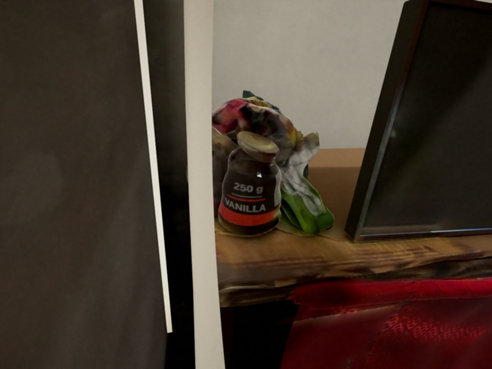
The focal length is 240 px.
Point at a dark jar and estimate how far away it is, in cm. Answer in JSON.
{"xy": [256, 183], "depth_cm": 31.4}
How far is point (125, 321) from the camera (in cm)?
46.7
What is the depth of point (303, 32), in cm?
59.3
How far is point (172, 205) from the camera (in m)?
0.746
